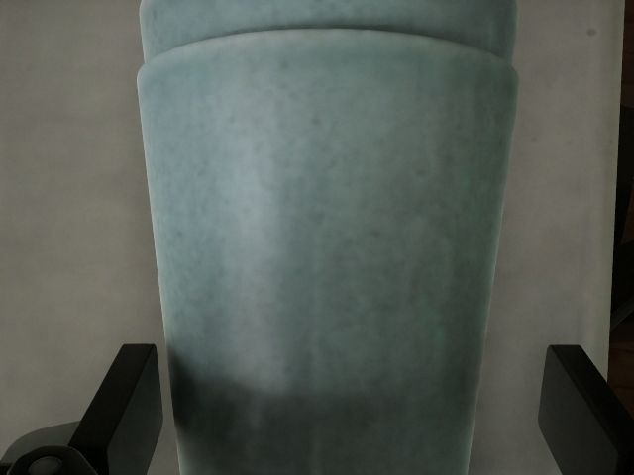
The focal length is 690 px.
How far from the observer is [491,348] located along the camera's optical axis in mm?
201

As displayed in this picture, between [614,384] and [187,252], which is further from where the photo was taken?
[614,384]

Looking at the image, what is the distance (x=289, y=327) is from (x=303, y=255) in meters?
0.013

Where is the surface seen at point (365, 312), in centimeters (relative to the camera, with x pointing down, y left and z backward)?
(1.4, -0.9, -12.7)

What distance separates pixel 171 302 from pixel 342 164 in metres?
0.048

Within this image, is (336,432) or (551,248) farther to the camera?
(551,248)

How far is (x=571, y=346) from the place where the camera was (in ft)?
0.483

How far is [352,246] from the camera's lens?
0.125 m

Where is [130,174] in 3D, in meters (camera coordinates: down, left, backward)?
(-0.019, 0.056, -0.207)

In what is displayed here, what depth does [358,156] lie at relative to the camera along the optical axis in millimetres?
124

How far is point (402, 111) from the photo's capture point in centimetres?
12.5

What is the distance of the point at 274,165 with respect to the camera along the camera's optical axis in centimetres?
12.5

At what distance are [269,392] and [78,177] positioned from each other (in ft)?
0.362

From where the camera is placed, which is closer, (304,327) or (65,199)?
(304,327)

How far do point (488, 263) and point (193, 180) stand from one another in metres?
0.063

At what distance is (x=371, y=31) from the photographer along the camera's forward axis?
0.123 metres

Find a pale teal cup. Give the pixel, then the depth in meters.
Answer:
(362, 210), 0.125 meters

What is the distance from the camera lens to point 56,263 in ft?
0.664
